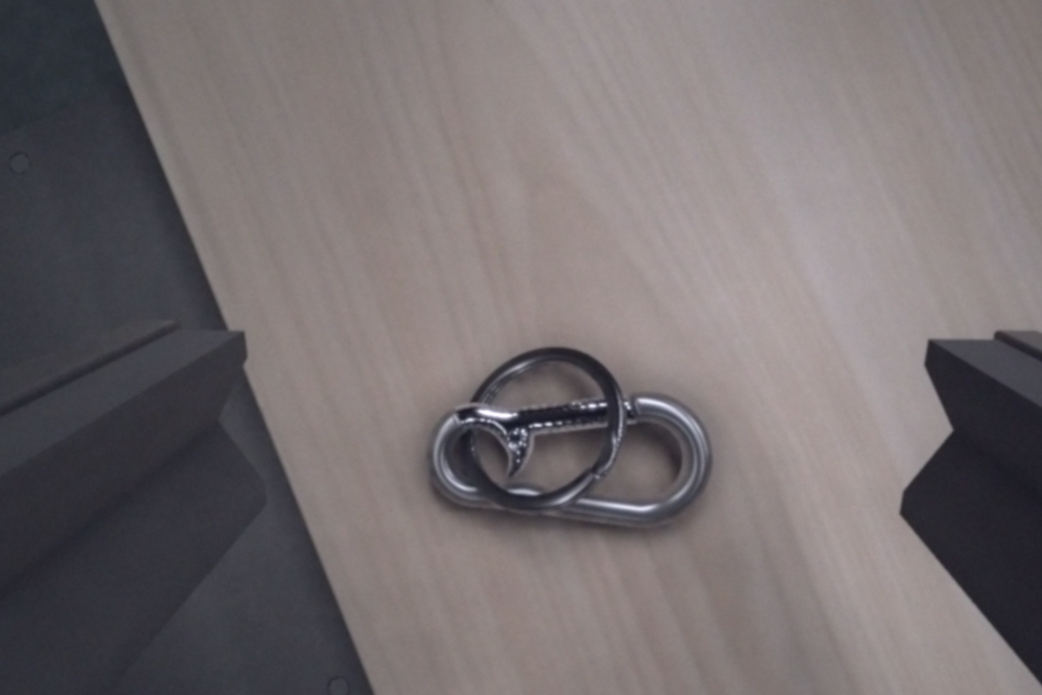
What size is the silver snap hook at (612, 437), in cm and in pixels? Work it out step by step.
Real span ≈ 4.6 cm
Opposite edges: (441, 417), (712, 450)
Span in the image = √((712 − 441)² + (450 − 417)²) = 273 px
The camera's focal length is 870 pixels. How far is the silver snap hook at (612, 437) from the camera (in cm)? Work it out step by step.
Depth = focal length × real span ÷ span in the image = 870 × 4.6 ÷ 273 = 14.7 cm
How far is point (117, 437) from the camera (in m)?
0.070
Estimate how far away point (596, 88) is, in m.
0.158
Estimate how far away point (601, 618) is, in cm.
15.4
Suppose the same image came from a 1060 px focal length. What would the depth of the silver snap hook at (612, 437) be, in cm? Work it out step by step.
Depth = focal length × real span ÷ span in the image = 1060 × 4.6 ÷ 273 = 17.9 cm
